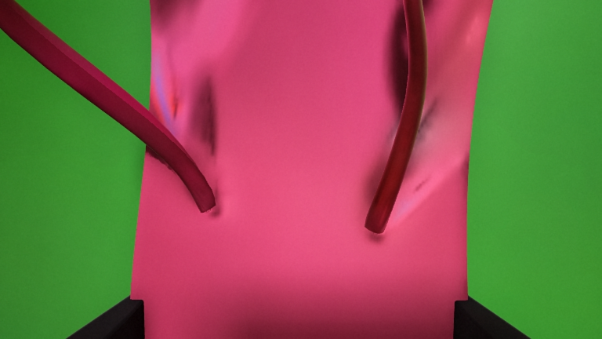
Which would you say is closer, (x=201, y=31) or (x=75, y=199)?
(x=201, y=31)

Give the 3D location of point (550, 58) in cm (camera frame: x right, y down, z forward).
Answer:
(7.6, -3.4, 14.6)

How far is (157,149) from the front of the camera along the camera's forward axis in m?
0.08

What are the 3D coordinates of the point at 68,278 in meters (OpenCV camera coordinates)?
(-0.082, 0.038, 0.169)

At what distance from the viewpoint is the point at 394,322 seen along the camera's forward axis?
9.1 centimetres

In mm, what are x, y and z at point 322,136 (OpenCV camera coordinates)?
(4, -6, 87)

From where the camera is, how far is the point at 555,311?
16.5 cm

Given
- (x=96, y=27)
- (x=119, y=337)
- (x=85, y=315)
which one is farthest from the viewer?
(x=85, y=315)

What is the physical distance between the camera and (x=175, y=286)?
9.1 cm

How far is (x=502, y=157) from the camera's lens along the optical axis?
15.3 cm

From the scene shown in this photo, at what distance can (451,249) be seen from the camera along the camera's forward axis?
89mm

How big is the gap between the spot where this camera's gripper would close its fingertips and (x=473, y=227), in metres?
0.08

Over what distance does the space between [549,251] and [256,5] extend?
0.13m

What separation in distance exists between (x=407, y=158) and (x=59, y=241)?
5.32 inches

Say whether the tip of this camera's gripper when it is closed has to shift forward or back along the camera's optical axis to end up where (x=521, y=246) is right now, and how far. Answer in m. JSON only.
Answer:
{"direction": "forward", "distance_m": 0.055}

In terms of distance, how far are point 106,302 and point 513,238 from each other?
142mm

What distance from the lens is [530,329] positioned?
16.7 centimetres

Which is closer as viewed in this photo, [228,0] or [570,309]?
[228,0]

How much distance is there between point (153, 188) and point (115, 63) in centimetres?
7.9

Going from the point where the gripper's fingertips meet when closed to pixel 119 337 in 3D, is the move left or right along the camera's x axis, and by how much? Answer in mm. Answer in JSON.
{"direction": "left", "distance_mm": 30}

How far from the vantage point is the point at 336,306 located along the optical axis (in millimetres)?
91

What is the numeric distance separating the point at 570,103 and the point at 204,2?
12.0 centimetres

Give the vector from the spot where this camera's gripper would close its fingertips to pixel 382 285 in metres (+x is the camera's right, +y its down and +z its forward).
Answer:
(0.016, -0.008, -0.014)

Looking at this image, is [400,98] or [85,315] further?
[85,315]

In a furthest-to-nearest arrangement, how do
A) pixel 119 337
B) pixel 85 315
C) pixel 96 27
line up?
1. pixel 85 315
2. pixel 96 27
3. pixel 119 337

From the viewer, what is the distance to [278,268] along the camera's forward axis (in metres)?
0.09
